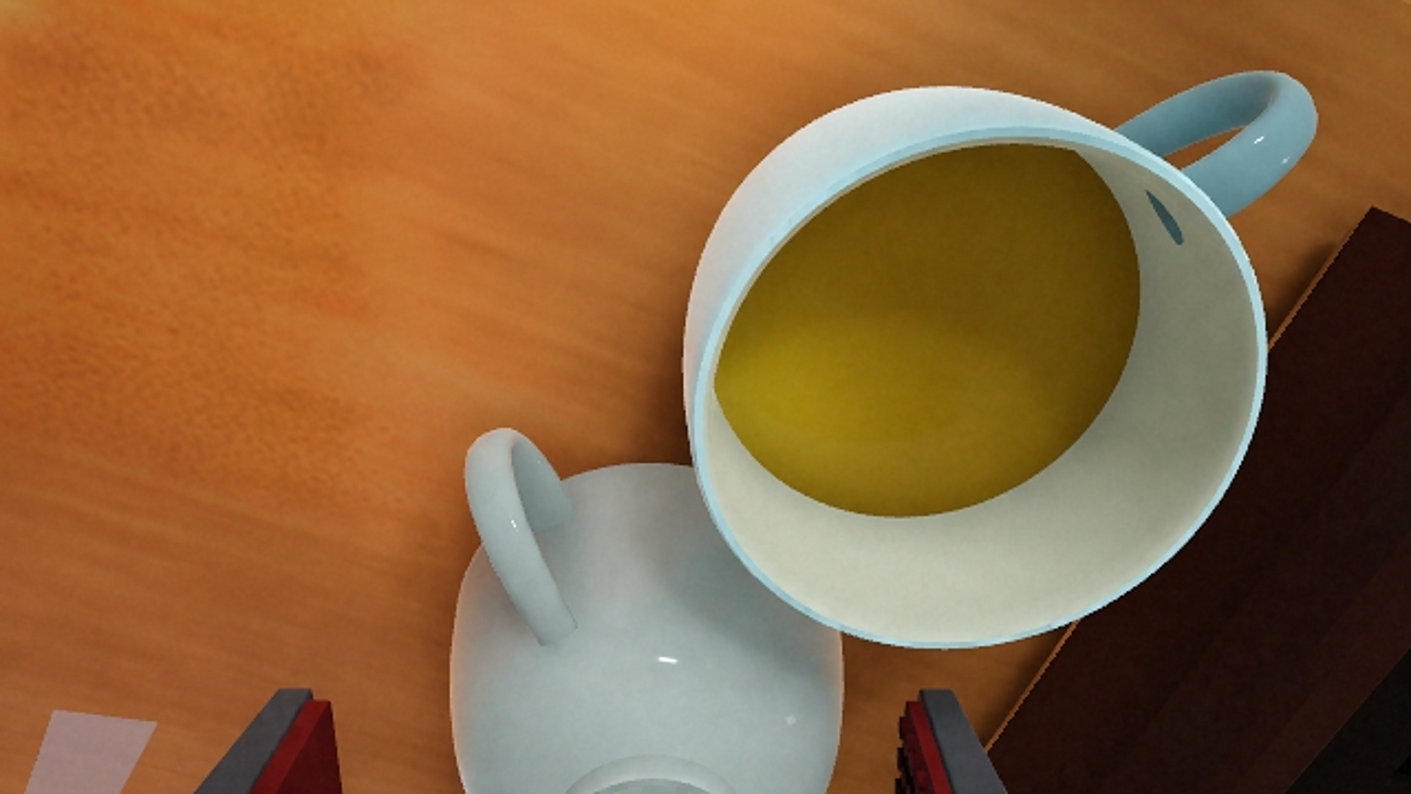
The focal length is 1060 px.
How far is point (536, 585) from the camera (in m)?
0.14
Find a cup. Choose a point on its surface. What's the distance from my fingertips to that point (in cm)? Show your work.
Where the fingertips would meet: pixel (622, 717), depth: about 16.2 cm
Cup: pixel (900, 435), depth: about 14.3 cm
Forward = object depth - fingertip depth = 14.3 - 16.2 = -1.9 cm
Right of the fingertips: about 3.9 cm
Down from the fingertips: about -4.4 cm
Distance = sqrt(forward^2 + right^2 + down^2) = sqrt((-1.9)^2 + 3.9^2 + (-4.4)^2) = 6.2 cm
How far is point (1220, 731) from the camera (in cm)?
13.8
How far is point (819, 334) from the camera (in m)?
0.14
